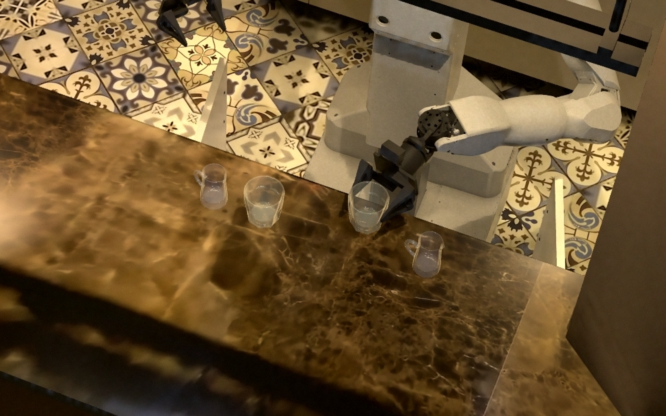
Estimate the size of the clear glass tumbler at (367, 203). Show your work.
True size ~ 10.3 cm
Edges: (359, 232), (373, 182)
Size in pixels = sqrt((373 - 359)**2 + (232 - 182)**2) = 52 px
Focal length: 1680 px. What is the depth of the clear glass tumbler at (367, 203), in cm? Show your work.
Distance from the camera = focal length * true size / size in pixels = 1680 * 10.3 / 52 = 332.8 cm
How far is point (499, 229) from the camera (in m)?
4.577
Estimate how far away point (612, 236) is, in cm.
288.9
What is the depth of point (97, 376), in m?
3.086
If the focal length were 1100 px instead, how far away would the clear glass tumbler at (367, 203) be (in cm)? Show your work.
Distance from the camera = focal length * true size / size in pixels = 1100 * 10.3 / 52 = 217.9 cm
